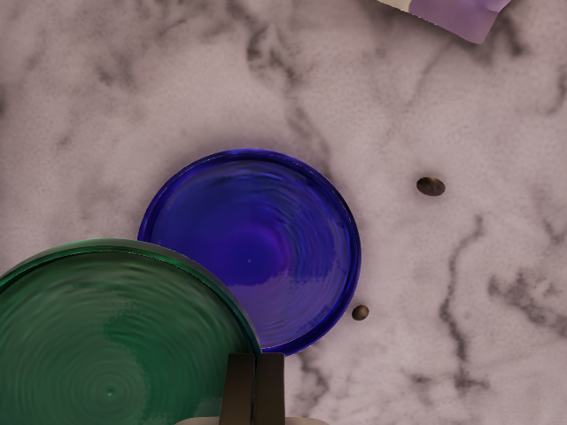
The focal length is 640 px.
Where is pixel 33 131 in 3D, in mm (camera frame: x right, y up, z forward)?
(-94, 30, 239)

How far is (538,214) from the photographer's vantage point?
0.822 ft

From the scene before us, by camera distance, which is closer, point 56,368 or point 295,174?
point 56,368

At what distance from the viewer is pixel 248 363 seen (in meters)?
0.167

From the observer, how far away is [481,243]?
25.4cm

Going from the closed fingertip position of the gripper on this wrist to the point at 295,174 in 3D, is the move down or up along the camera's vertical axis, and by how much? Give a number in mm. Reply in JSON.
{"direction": "up", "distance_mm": 62}

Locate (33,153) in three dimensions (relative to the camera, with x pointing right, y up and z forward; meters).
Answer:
(-0.095, 0.022, 0.241)

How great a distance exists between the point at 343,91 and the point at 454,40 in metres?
0.044

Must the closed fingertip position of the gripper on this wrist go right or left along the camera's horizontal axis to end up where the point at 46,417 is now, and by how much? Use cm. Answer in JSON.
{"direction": "left", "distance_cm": 5.9}

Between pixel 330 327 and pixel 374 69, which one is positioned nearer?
pixel 374 69

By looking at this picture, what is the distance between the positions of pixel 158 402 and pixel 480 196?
14.5 centimetres

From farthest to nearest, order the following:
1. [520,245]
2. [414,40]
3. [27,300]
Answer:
[520,245] > [414,40] > [27,300]

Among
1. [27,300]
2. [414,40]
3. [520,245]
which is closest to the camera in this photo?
[27,300]

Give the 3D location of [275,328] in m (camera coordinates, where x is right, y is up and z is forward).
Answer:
(-0.003, -0.047, 0.259)

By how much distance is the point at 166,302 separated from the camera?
0.169m

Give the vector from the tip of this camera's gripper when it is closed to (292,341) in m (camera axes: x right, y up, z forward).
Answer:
(0.011, -0.005, 0.086)

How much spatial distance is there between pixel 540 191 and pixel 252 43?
0.124 meters

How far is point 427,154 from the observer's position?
24.3cm

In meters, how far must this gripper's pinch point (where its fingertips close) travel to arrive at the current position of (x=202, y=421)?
0.032

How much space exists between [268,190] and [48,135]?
85 mm

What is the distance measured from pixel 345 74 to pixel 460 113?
0.046m

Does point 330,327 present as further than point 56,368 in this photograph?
Yes

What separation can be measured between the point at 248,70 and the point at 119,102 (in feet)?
0.162

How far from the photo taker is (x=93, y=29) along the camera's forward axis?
229 millimetres

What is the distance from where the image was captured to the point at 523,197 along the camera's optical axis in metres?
0.248

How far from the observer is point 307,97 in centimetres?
23.7

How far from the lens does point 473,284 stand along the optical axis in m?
0.259
